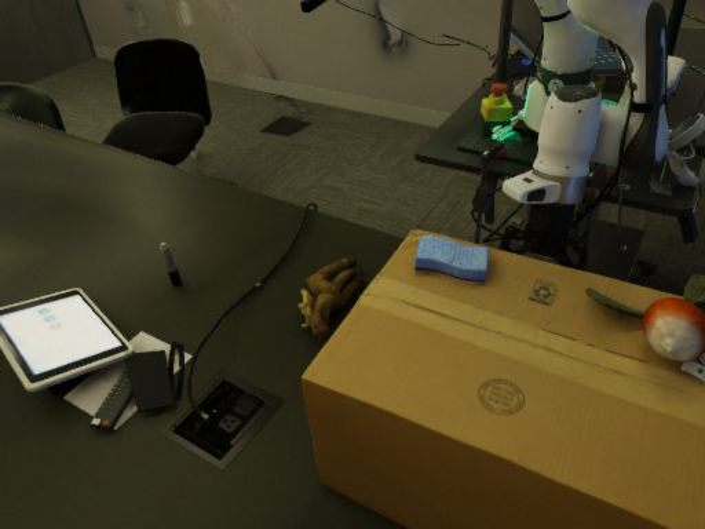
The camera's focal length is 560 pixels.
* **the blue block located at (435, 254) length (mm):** 105
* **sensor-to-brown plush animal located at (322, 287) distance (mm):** 1149
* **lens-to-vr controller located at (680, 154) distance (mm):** 1112
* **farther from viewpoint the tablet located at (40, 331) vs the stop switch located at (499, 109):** stop switch
